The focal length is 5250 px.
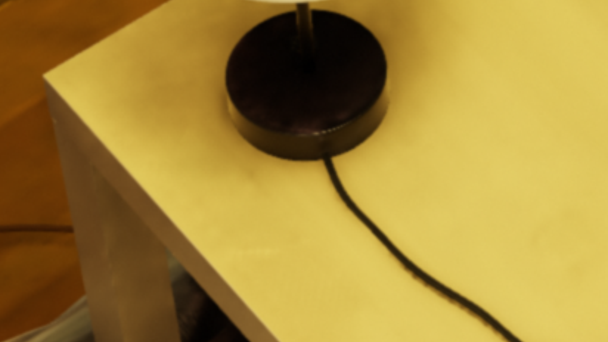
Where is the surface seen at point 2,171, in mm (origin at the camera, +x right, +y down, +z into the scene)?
(-299, 1, 5200)

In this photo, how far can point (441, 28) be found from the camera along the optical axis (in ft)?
12.718

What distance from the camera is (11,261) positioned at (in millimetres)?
5129

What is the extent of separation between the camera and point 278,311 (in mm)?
3731

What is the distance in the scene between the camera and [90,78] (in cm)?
387.2

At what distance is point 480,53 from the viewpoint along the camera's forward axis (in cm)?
385.9

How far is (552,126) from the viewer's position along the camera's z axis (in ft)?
12.512

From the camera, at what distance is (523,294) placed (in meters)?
3.724

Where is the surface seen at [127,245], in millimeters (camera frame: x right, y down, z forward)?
(-134, 57, 3993)

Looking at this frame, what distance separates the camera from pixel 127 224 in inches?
156.53

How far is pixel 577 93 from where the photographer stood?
3.830 m
